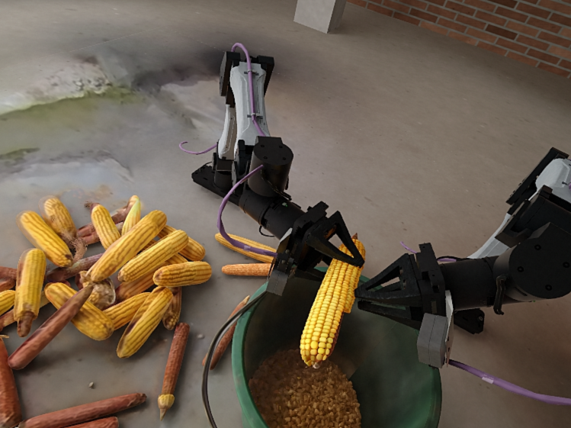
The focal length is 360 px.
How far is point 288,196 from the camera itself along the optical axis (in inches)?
21.55

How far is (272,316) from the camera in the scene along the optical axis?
637mm

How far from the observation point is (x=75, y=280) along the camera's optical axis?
75.6cm

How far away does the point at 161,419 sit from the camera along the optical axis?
2.025ft

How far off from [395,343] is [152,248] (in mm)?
531

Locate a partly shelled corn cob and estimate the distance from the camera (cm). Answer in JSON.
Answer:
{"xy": [328, 305], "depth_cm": 43.0}

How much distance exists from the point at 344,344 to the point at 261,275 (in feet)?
0.878

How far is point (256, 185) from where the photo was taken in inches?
19.81

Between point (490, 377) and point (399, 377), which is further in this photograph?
point (399, 377)

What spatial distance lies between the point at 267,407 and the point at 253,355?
4.12 inches

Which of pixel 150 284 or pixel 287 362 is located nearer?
pixel 287 362

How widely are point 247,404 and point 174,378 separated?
0.272 metres

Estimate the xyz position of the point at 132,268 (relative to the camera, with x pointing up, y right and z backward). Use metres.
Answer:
(-0.114, -0.320, -0.742)

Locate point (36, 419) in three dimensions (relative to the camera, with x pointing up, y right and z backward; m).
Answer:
(-0.332, -0.404, -0.575)

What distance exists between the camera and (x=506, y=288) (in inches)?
14.38

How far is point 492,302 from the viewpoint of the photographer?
1.351 feet

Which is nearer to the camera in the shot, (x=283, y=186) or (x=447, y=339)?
(x=447, y=339)

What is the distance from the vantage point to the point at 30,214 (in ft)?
2.733

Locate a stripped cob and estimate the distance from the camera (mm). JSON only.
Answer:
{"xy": [174, 360], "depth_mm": 680}
